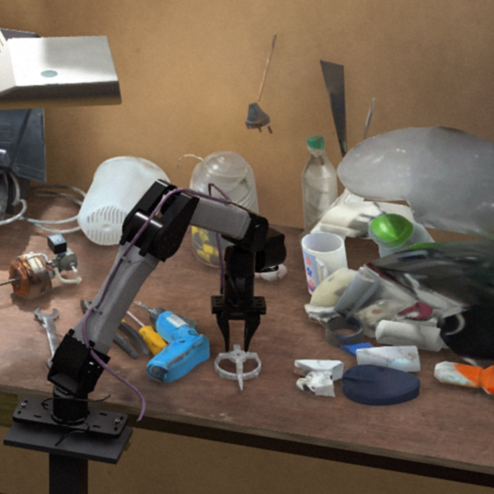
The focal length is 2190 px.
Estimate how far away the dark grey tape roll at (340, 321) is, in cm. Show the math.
Real span ≈ 7.4 cm
Edges: (325, 331), (363, 331)
Apparent span = 363 - 325 = 38 px
Depth = focal length * real span / apparent span = 2190 * 7.4 / 38 = 426.5 cm
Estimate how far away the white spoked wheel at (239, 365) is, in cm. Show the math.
Real span ≈ 8.6 cm
Edges: (218, 354), (258, 376)
Apparent span = sqrt((258 - 218)^2 + (376 - 354)^2) = 46 px
Depth = focal length * real span / apparent span = 2190 * 8.6 / 46 = 409.4 cm
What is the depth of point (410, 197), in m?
4.409
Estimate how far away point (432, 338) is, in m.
4.181
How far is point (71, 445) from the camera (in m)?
3.899
